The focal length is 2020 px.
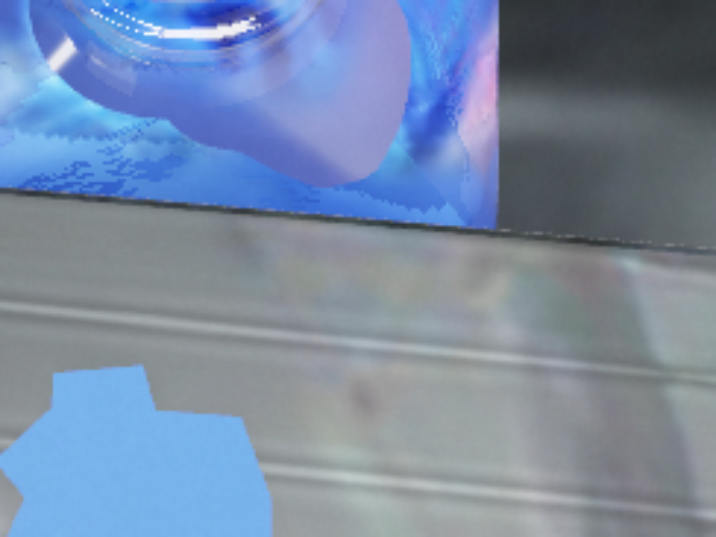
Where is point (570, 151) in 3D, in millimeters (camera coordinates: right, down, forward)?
(42, -23, 409)

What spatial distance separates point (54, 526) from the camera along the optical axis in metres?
0.218

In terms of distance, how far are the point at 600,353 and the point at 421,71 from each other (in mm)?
43

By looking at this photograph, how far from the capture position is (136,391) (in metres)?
0.224

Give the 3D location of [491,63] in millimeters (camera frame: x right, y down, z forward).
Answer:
(17, -26, 257)

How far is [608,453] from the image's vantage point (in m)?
0.225

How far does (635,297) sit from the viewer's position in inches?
9.11

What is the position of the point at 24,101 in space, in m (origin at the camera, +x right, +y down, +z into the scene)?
(-0.040, -0.020, 0.243)

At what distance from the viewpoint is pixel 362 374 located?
0.226 metres

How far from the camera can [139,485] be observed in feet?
0.723

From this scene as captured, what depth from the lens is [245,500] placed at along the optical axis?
0.220 m

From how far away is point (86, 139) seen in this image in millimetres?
242

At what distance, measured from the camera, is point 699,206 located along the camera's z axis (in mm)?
406
